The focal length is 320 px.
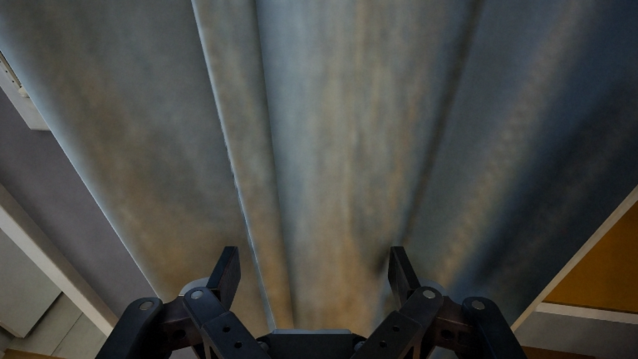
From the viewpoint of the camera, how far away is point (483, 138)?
176mm

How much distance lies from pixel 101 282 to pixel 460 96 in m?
0.533

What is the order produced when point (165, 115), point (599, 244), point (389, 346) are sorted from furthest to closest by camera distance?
1. point (599, 244)
2. point (165, 115)
3. point (389, 346)

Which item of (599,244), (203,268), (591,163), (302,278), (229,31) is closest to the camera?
(229,31)

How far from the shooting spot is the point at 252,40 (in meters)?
0.092

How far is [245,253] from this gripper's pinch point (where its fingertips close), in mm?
44

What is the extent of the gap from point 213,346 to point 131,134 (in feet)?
0.286

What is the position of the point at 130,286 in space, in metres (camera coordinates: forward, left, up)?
(0.469, 0.275, -0.155)

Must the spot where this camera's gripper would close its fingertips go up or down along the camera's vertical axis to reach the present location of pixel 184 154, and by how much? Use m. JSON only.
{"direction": "up", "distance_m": 0.053}

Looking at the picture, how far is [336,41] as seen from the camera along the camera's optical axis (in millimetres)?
85

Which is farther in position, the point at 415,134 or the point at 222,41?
the point at 415,134

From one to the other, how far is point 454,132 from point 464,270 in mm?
119

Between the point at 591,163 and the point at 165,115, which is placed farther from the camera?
the point at 591,163

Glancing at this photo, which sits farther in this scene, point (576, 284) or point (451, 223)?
point (576, 284)

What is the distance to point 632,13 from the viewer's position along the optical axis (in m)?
0.139

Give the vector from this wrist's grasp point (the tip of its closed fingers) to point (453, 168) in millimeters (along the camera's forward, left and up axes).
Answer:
(7, -87, 49)

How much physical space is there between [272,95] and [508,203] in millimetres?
176

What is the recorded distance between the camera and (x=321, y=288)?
0.163m

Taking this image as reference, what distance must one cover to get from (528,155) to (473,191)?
35 mm

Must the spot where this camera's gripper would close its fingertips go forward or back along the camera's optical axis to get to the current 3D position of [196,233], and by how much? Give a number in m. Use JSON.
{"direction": "back", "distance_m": 0.020}

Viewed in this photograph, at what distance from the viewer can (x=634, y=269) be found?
59.9cm

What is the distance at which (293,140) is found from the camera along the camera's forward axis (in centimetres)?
11.0

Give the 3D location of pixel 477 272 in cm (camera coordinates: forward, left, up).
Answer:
(28.5, -14.0, -8.2)

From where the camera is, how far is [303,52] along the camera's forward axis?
0.089 metres

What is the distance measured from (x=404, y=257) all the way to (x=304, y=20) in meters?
0.128

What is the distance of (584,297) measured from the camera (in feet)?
1.837

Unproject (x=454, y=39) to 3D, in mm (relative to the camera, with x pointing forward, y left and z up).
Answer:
(148, -63, 64)
